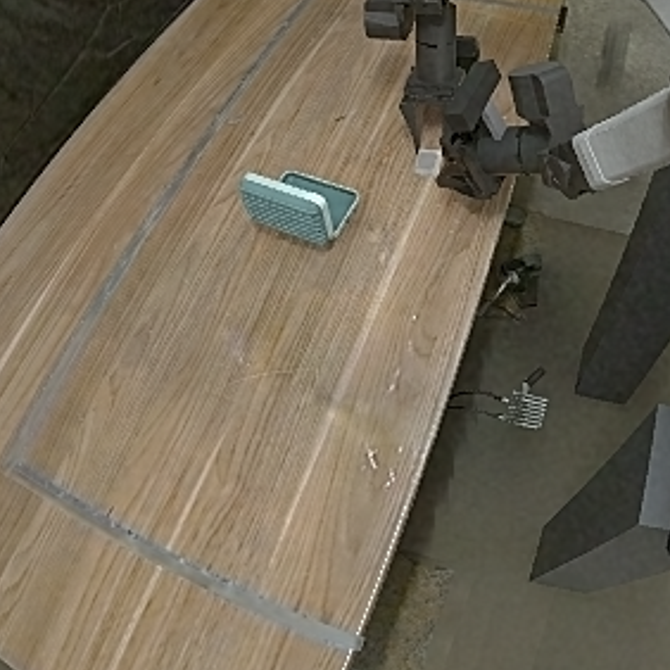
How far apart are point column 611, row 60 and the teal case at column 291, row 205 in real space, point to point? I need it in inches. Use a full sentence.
Measured point to point, point column 611, row 60 and the teal case at column 291, row 205 are 38.4 inches apart.
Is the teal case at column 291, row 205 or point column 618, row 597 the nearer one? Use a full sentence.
In this photo, of the teal case at column 291, row 205 and point column 618, row 597, the one closer to the camera is the teal case at column 291, row 205.
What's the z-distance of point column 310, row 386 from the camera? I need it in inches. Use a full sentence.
Relative to the camera, point column 310, row 386 sits at a depth of 27.4 inches.
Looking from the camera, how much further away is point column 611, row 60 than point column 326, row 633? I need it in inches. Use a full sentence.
The depth of point column 611, row 60 minus the depth of point column 326, row 633 comes out to 25.0 inches.
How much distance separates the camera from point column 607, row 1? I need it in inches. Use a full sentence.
Along the camera's viewing axis, point column 607, row 1 is 42.4 inches out.
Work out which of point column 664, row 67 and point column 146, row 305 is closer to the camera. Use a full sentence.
Of point column 664, row 67 and point column 146, row 305, the shallower in depth is point column 146, row 305.
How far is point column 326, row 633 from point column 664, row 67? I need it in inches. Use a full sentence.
Between point column 326, row 633 and point column 664, row 67, the distance is 51.6 inches.
